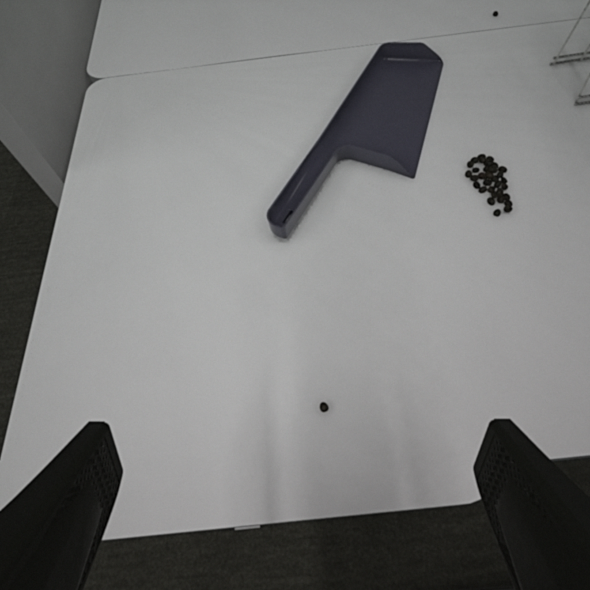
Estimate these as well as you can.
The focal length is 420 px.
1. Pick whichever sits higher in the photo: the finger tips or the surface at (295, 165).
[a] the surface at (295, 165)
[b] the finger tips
a
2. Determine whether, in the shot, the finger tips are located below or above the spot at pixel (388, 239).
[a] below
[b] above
a
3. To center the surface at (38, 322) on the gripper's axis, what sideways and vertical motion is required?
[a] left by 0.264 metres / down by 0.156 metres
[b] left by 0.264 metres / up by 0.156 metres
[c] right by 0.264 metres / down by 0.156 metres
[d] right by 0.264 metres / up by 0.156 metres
a
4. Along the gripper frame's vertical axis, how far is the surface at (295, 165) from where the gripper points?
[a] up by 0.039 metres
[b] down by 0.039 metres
b
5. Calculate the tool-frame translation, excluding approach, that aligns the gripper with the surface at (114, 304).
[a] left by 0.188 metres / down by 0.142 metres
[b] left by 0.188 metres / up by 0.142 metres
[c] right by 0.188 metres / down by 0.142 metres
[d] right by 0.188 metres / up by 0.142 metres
a
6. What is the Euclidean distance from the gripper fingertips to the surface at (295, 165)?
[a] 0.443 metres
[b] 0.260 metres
a
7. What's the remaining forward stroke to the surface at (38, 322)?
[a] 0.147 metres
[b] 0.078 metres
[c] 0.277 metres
c
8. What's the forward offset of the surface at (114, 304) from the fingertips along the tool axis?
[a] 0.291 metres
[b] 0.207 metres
a
